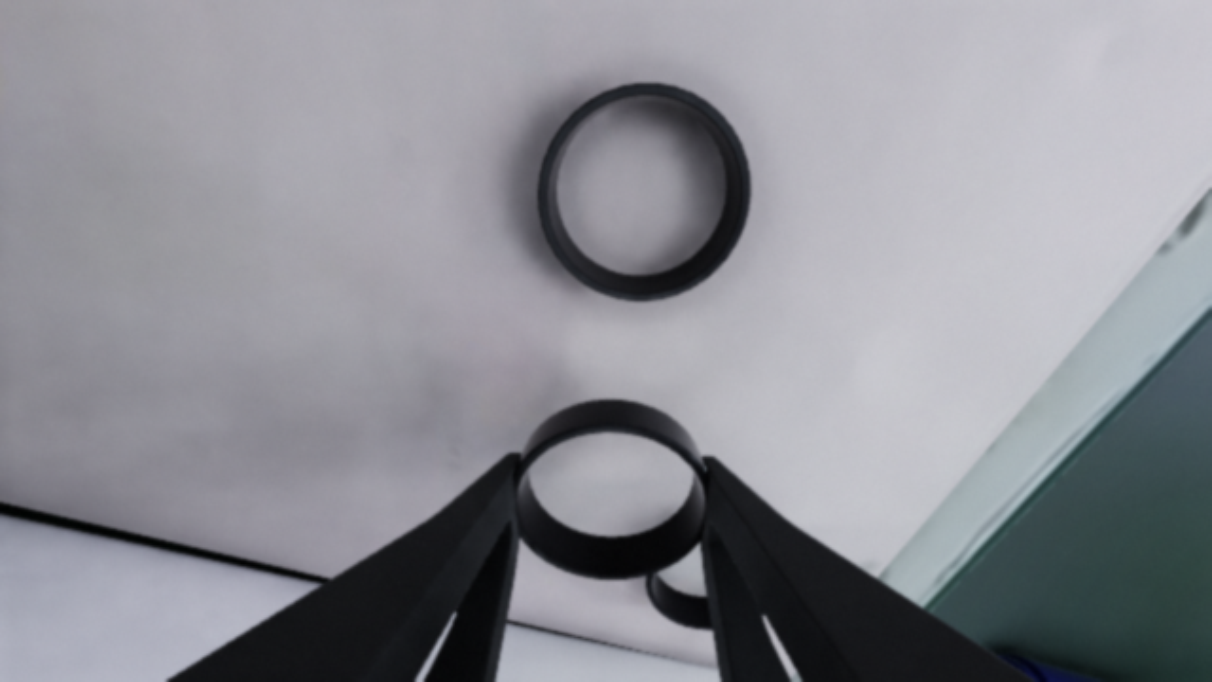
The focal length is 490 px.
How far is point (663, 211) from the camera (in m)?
0.113
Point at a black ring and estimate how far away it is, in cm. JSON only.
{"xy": [623, 559], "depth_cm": 11.6}
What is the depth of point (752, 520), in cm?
7.8
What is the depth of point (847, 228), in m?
0.114
